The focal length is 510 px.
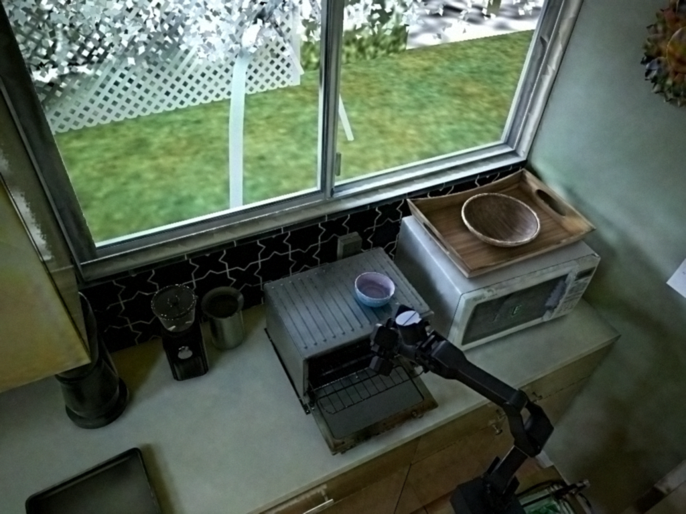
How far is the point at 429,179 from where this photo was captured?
184.9 cm

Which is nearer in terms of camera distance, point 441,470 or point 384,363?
point 384,363

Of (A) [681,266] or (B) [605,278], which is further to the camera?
(B) [605,278]

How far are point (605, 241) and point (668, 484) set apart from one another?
2.888 feet

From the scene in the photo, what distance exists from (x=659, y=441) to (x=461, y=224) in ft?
3.42

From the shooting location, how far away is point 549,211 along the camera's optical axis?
177.1 centimetres

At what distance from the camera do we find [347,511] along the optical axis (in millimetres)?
1704

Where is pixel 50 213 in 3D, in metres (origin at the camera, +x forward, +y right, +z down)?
(1.194, -0.682, -0.102)

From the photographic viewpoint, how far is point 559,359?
67.71 inches

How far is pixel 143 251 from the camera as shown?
1503 mm

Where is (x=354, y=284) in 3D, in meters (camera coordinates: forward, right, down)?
(1.562, 0.036, 0.085)

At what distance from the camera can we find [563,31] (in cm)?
167.0

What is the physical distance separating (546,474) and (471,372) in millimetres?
710

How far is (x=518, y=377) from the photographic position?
1.66 meters

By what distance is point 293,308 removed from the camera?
58.44 inches

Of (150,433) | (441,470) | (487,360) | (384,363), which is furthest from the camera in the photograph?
(441,470)

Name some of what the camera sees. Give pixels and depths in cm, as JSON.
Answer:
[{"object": "mauve bowl", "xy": [374, 292], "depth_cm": 152.5}, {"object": "round brown container", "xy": [520, 222], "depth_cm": 169.5}, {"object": "coffee grinder", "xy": [178, 340], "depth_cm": 148.6}]

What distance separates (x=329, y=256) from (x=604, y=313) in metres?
1.01
